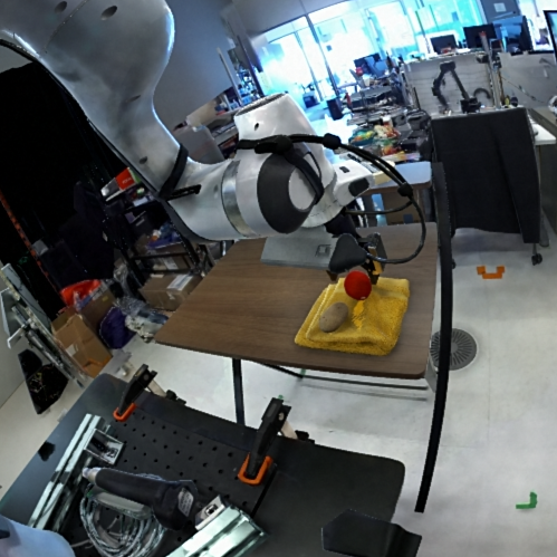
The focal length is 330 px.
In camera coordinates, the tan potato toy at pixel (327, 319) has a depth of 20.9 inches.
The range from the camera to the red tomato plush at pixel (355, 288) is 22.1 inches.
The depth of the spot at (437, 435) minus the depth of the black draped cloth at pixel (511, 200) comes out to -19.9 inches.
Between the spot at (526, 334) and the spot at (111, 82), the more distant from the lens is the spot at (526, 334).
